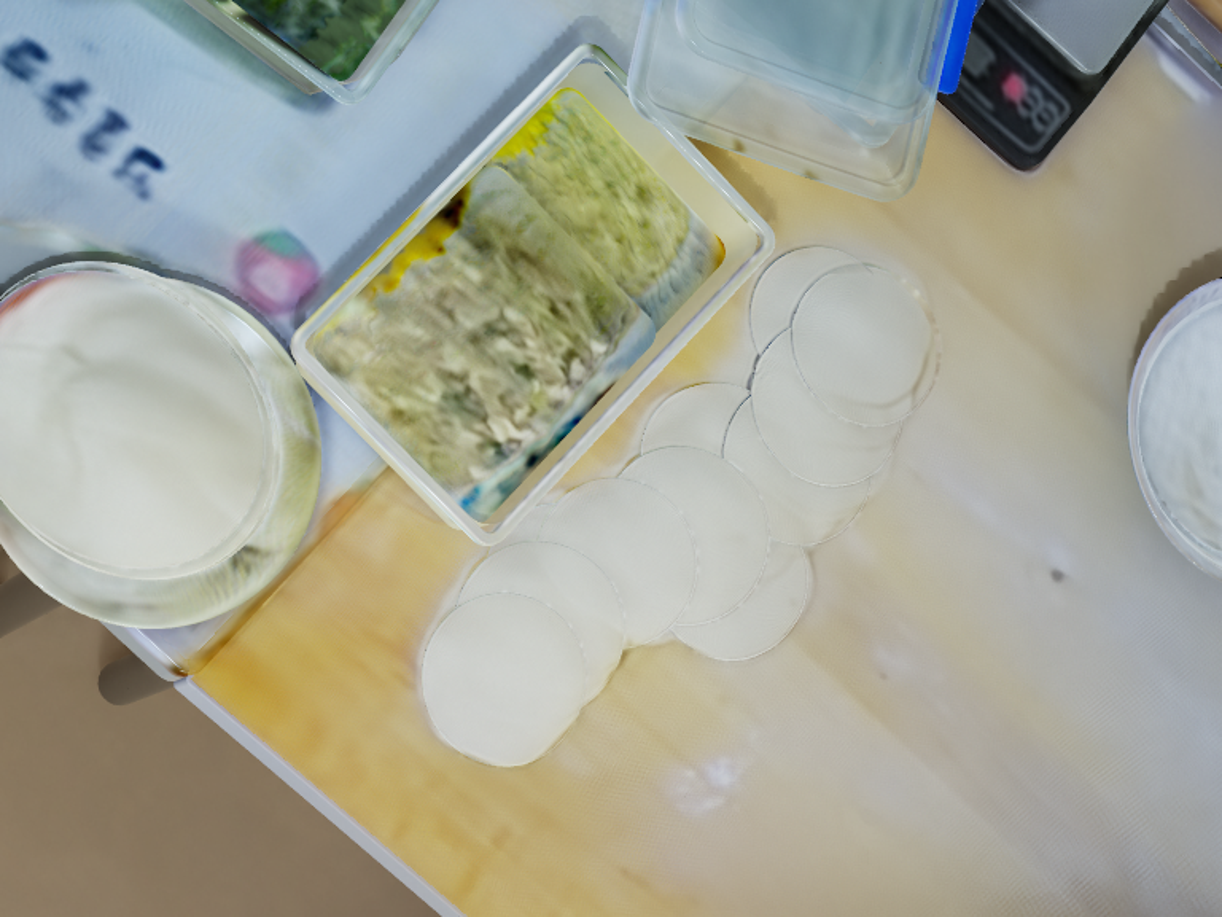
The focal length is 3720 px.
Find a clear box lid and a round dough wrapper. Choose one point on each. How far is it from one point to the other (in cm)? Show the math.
Clear box lid: at (797, 145), depth ~ 241.7 cm
Round dough wrapper: at (721, 583), depth ~ 245.1 cm
Difference in the image plane ~ 28.9 cm
Depth difference = 245.1 - 241.7 = 3.4 cm
Distance = sqrt(difference in the image plane**2 + depth difference**2) = sqrt(28.9**2 + 3.4**2) = 29.1 cm
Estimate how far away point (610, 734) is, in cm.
241.6
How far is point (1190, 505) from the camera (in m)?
2.538
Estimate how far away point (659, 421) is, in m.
2.457
